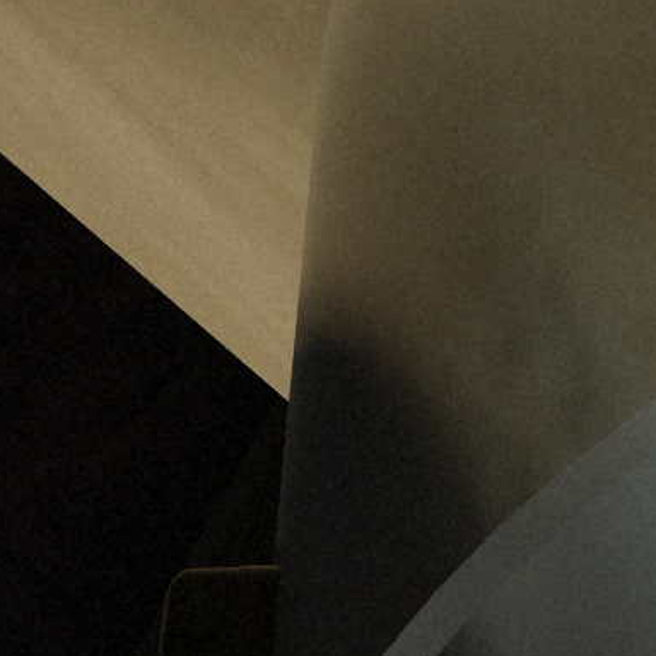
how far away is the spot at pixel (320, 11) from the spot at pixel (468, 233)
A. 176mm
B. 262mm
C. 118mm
A
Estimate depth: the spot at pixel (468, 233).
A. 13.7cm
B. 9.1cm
B
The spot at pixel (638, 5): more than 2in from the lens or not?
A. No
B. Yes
B
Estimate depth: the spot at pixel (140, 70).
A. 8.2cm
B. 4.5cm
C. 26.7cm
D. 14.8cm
C
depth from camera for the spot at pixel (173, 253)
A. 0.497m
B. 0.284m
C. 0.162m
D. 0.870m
B
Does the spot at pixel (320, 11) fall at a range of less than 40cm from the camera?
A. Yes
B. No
A
